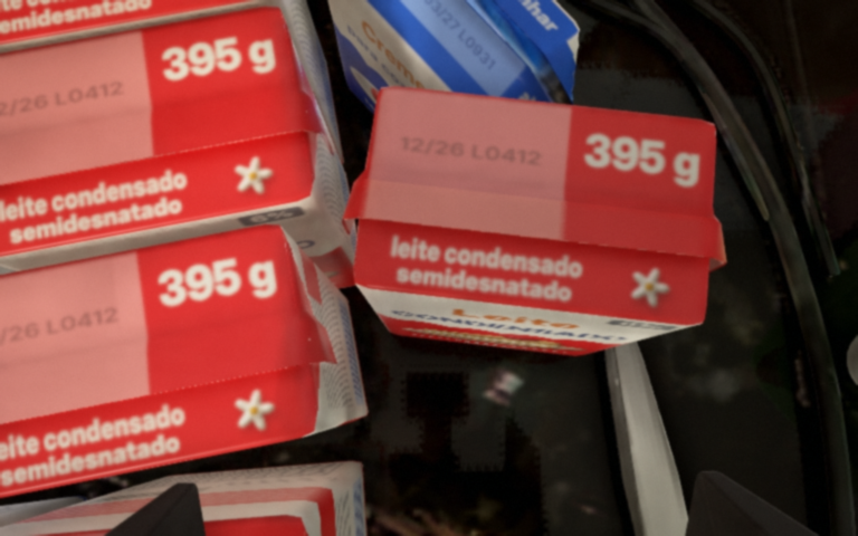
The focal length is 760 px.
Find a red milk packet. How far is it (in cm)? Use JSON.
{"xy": [634, 223], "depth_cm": 14.0}
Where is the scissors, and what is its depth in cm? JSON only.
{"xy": [628, 374], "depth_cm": 24.0}
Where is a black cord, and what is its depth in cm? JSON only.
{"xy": [804, 178], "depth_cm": 25.5}
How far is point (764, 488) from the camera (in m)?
0.243
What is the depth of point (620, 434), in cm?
23.8
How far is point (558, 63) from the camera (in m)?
0.181
